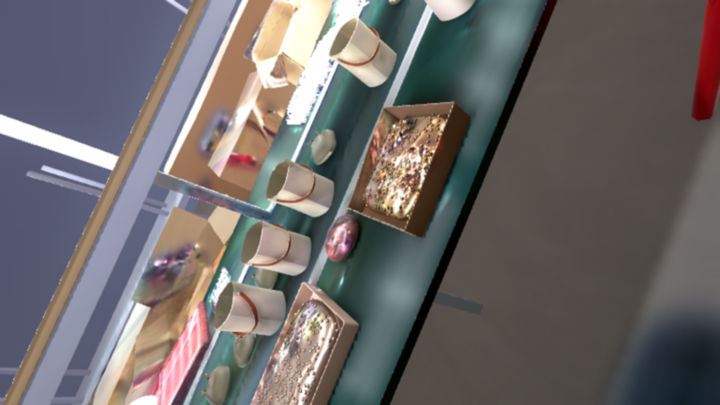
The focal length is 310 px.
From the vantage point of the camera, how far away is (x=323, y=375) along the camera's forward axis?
1.856ft

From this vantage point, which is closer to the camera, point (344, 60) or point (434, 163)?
point (434, 163)

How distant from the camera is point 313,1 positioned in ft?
4.542

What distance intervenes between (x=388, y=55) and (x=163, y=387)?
146.0cm

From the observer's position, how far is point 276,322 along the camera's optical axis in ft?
2.587

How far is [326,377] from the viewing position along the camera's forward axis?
0.571 metres

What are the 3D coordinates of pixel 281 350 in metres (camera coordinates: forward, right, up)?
(0.683, -0.172, -0.324)

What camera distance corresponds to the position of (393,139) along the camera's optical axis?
2.145ft

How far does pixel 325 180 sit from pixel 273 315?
0.368m

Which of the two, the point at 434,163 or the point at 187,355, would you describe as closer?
the point at 434,163

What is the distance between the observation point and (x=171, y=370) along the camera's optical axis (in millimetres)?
1232

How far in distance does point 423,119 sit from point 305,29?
1044 millimetres

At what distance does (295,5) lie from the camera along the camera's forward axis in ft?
5.199

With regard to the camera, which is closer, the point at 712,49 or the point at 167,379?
the point at 712,49

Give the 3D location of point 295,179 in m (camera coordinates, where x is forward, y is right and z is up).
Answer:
(0.762, -0.157, 0.056)

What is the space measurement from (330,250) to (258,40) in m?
1.330

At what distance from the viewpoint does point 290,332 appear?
2.229 ft

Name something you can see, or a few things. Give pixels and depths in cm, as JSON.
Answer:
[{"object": "pink slab", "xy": [187, 343], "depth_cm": 120.4}, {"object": "small beige shell-like lid", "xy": [323, 149], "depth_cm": 92.1}]
